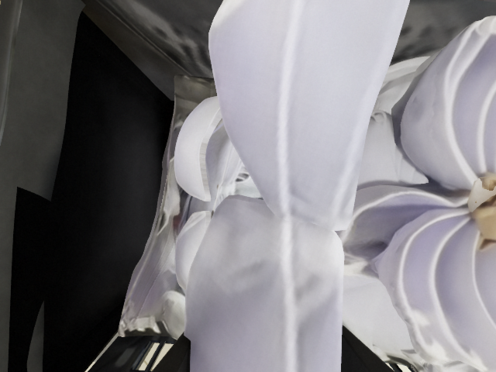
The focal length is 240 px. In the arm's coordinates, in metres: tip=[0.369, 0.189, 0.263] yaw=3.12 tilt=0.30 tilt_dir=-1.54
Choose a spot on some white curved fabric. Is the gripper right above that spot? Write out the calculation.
White curved fabric: at (197, 187)
Where the gripper would land: (256, 235)
Offset right in the image: about -0.060 m
Offset up in the image: about 0.051 m
Image right, in the arm's axes = (cos(yaw), sin(yaw)) = (cos(3.12), sin(3.12)) = (-1.000, 0.022)
Image up, in the arm's axes = (-sin(yaw), cos(yaw)) = (-0.022, -1.000)
Move = offset right * image right + offset up * image up = -0.060 * (-1.000, 0.022) + 0.051 * (-0.022, -1.000) = (0.059, -0.052) m
New position = tip + move = (0.369, 0.189) + (0.059, -0.052) = (0.428, 0.137) m
Length of the move = sqrt(0.059^2 + (-0.052)^2) = 0.079 m
Lined up (within 0.02 m)? 0.079 >= 0.02, so no
